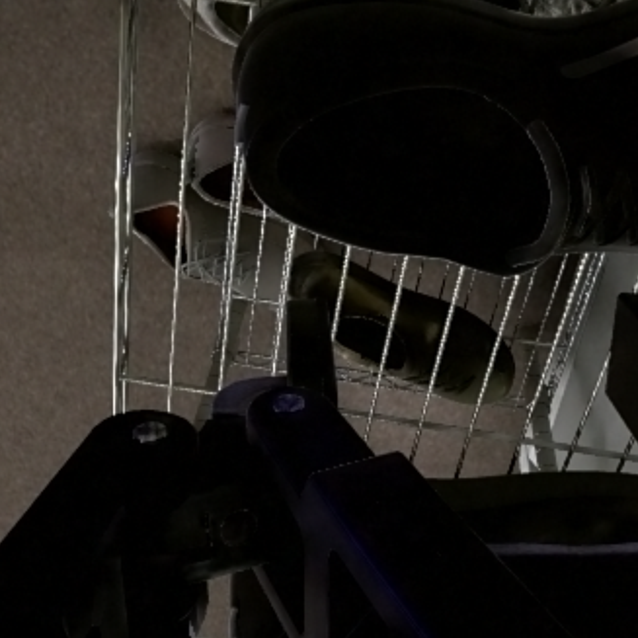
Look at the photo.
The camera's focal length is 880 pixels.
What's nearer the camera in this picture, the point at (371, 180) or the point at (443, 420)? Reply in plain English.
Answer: Measured from the camera, the closer of the point at (371, 180) and the point at (443, 420) is the point at (371, 180).
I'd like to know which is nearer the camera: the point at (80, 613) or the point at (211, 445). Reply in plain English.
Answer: In the comparison between the point at (80, 613) and the point at (211, 445), the closer to the camera is the point at (80, 613).
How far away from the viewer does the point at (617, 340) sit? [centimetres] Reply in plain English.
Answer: Looking through the camera, the point at (617, 340) is about 16.5cm away.
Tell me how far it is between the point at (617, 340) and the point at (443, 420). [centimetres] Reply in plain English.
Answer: A string stretched from the point at (617, 340) to the point at (443, 420) would measure 115.5cm.
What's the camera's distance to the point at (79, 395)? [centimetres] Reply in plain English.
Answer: The camera is separated from the point at (79, 395) by 134.4cm.
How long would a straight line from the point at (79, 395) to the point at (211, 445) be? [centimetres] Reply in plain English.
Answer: distance from the point at (79, 395) to the point at (211, 445) is roughly 127.1cm
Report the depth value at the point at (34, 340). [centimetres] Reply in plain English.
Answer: The z-distance from the camera to the point at (34, 340) is 128.9cm.
